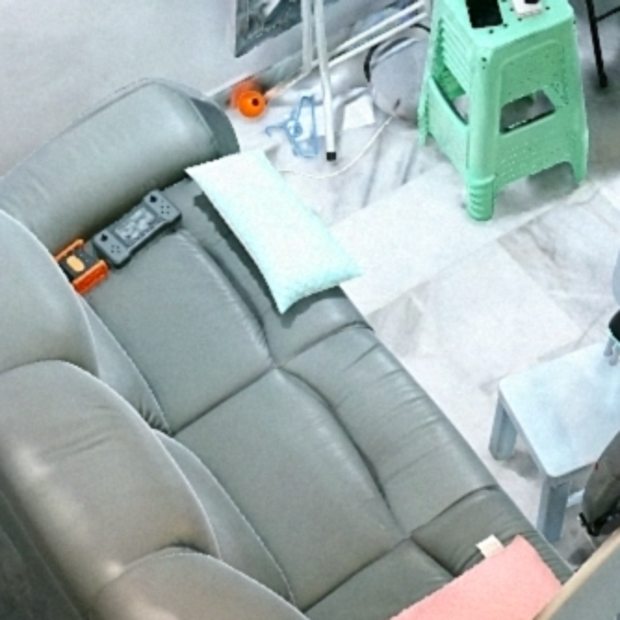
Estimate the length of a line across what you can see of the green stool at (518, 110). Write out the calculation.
Physical size: about 46.2 cm
Edges: (418, 110), (584, 110)
Apparent size = 584 - 418 = 166 px
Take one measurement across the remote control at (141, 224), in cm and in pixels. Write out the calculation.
Physical size: about 20.9 cm
Edges: (103, 256), (170, 202)
Apparent size = sqrt((170 - 103)^2 + (256 - 202)^2) = 86 px
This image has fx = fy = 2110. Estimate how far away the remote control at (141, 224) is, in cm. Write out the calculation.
Distance from the camera = focal length * physical size / apparent size = 2110 * 20.9 / 86 = 512.8 cm
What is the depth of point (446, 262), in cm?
557.4
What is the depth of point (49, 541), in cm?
409.6
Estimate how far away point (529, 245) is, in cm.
559.2
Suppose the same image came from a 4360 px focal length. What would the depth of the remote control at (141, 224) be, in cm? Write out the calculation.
Distance from the camera = focal length * physical size / apparent size = 4360 * 20.9 / 86 = 1059.6 cm
